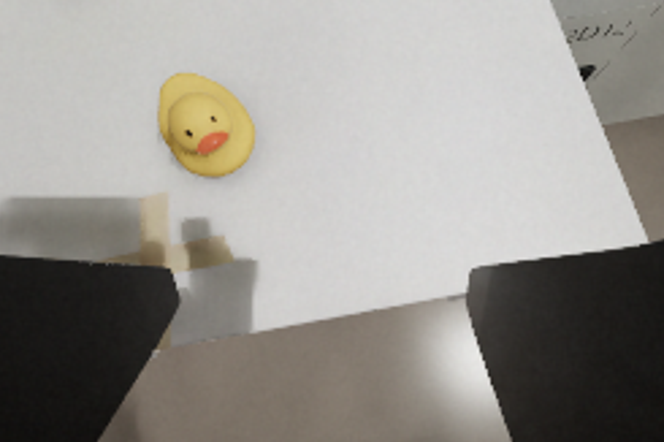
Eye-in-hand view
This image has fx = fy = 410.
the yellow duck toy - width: 3.1 in
